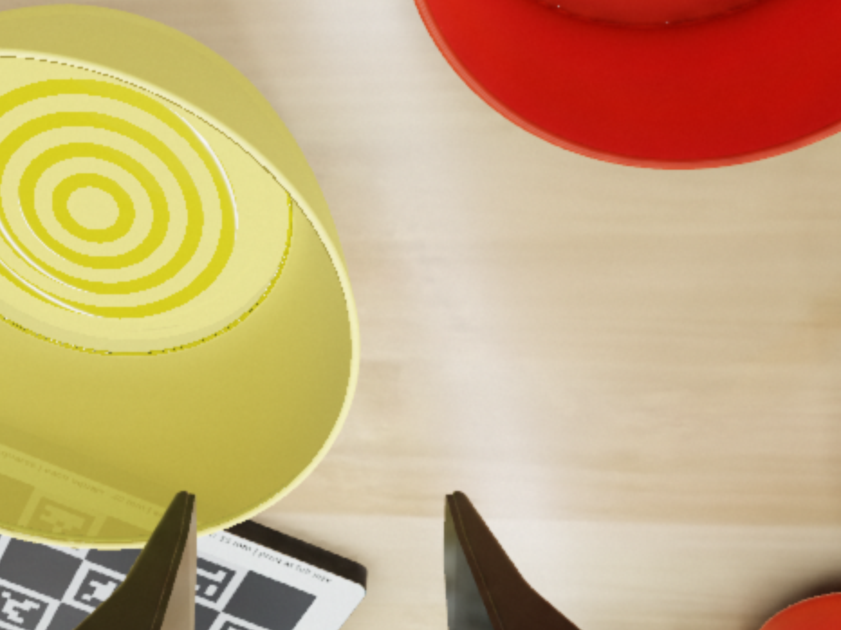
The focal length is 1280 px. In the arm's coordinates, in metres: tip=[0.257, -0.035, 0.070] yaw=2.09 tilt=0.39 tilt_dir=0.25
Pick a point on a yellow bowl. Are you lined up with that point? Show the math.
Yellow bowl: at (60, 352)
Where the gripper would land: (346, 306)
Error right in the picture ≈ -0.068 m
Error up in the picture ≈ -0.049 m
Picture right, in the arm's axes = (cos(yaw), sin(yaw)) = (cos(2.09), sin(2.09)) = (-0.496, 0.868)
Picture up, in the arm's axes = (-sin(yaw), cos(yaw)) = (-0.868, -0.496)
Move = error right × picture right + error up × picture up = -0.068 × (-0.496, 0.868) + (-0.049) × (-0.868, -0.496) = (0.076, -0.035) m
Goal = tip + move = (0.257, -0.035) + (0.076, -0.035) = (0.333, -0.070) m
Distance to move = √(0.076² + (-0.035)²) = 0.084 m
Lined up (within 0.02 m)? 0.084 ≥ 0.02, so no
